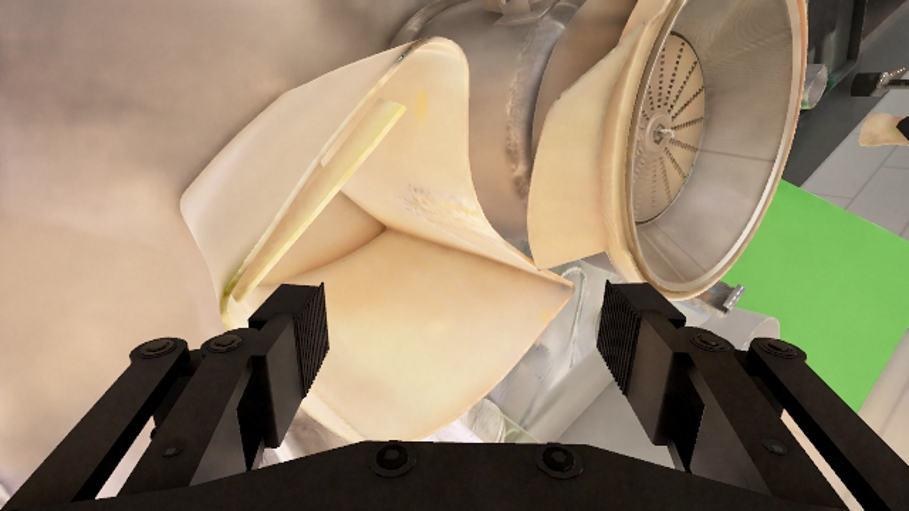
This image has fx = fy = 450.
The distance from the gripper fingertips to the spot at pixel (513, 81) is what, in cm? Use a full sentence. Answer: The gap between the jaw tips and the spot at pixel (513, 81) is about 19.8 cm.
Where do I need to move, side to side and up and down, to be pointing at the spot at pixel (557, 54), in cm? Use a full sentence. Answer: To line the gripper up with the spot at pixel (557, 54), it should move 5.2 cm right and 6.5 cm up.
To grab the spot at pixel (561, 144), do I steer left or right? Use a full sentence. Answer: The lateral correction needed for the spot at pixel (561, 144) is to the right.
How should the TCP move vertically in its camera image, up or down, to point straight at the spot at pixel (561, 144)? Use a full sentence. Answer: For the fingers to point right at the spot at pixel (561, 144), the wrist-cam view says move up.
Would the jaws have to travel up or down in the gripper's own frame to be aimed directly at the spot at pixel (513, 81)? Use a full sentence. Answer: For pointing at the spot at pixel (513, 81), the required vertical shift in the gripper's frame is up.
